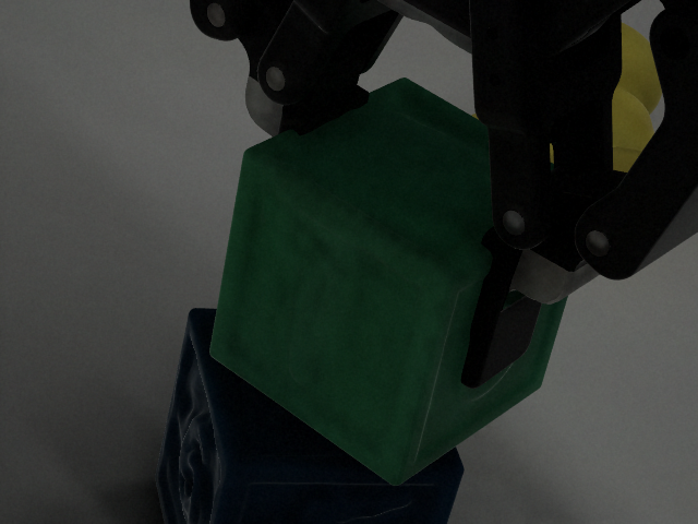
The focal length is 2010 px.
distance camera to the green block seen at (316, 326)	0.411 meters.
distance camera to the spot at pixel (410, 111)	0.434 meters.
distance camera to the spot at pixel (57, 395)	0.517 meters.
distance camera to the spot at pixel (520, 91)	0.365 meters.
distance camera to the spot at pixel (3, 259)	0.557 meters.
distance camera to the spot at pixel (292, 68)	0.406 meters.
